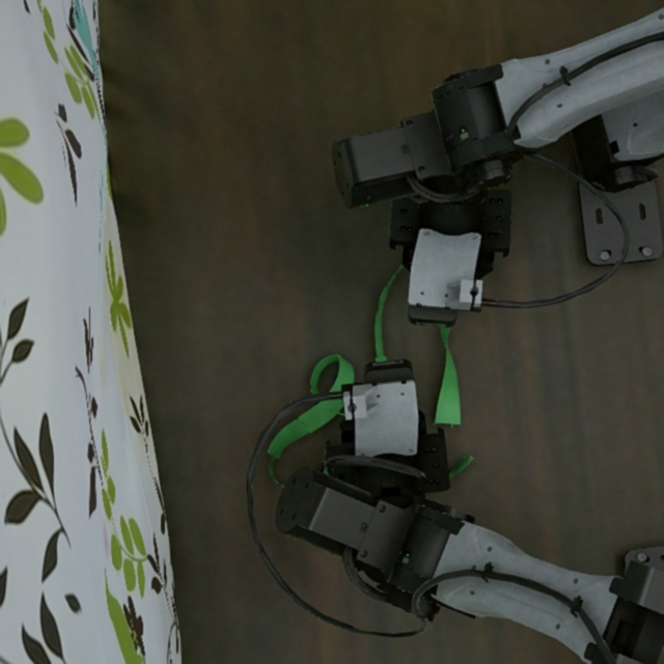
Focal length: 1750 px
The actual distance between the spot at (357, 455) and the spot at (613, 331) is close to 0.33 m.
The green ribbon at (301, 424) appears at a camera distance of 1.59 m.
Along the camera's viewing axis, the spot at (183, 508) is 1.60 m out.
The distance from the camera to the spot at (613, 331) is 1.62 m.
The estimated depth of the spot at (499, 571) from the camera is 1.27 m.
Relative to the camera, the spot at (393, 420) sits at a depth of 1.45 m.
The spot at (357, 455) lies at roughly 1.41 m from the camera.
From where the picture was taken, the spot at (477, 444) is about 1.61 m away.
